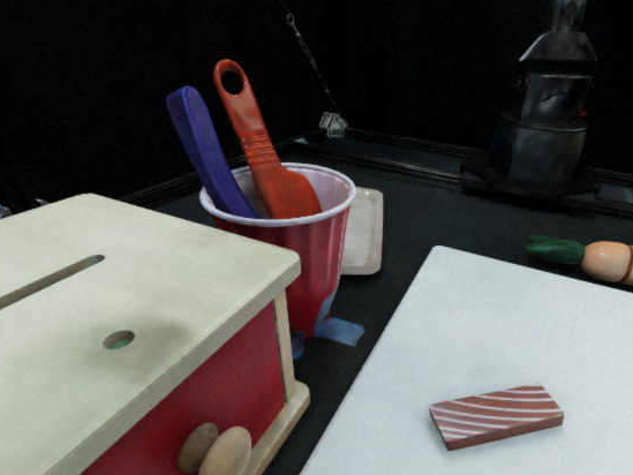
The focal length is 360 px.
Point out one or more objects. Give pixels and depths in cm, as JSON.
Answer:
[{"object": "orange-red utensil", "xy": [296, 201], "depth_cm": 28.2}, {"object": "toy carrot", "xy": [613, 268], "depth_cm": 30.3}, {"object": "blue utensil", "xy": [193, 137], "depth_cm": 23.8}, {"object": "striped reddish block", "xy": [524, 404], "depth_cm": 18.8}]

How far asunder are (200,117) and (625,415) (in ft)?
1.070

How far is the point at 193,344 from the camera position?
12.3 cm

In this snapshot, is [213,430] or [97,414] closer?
[97,414]

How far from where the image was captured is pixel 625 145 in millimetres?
600

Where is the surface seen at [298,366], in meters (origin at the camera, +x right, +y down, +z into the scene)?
(-0.009, 0.092, 0.251)

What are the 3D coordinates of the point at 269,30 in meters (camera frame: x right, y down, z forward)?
(-0.060, -0.325, 0.636)

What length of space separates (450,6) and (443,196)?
14.56 inches

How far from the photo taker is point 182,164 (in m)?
0.548

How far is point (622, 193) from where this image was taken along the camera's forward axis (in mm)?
543

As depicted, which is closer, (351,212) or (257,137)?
(257,137)

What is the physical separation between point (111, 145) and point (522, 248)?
48.3cm

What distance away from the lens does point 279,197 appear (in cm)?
27.7

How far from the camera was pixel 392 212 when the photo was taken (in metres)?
0.478

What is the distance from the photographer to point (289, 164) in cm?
28.9

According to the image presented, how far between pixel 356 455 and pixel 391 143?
693 mm

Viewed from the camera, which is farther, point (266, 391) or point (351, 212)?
point (351, 212)

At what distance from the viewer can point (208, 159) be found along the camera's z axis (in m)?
0.242
